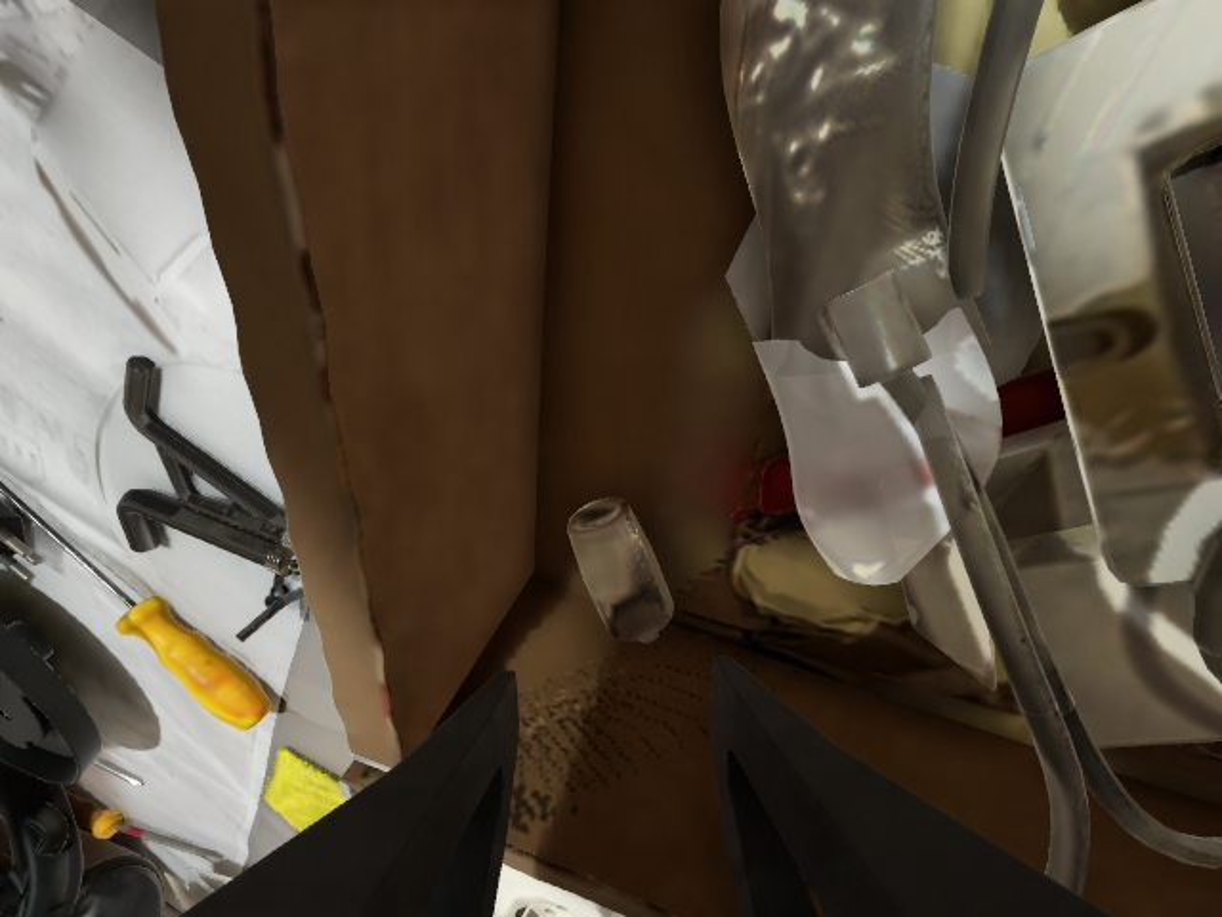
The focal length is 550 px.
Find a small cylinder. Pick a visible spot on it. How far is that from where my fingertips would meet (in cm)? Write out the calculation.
Where the fingertips would meet: at (613, 692), depth ≈ 9.8 cm
Small cylinder: at (621, 604), depth ≈ 12.9 cm
Ahead = object depth - fingertip depth = 12.9 - 9.8 = 3.1 cm
Right of the fingertips ≈ 0.2 cm
Down from the fingertips ≈ -0.7 cm
Distance = sqrt(ahead^2 + right^2 + down^2) = sqrt(3.1^2 + 0.2^2 + (-0.7)^2) = 3.2 cm
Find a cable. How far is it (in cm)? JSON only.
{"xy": [965, 270], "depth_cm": 7.1}
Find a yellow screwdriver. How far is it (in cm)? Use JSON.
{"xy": [155, 625], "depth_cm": 23.0}
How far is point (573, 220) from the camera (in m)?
0.108
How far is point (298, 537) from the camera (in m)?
0.080
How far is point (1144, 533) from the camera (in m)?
0.076
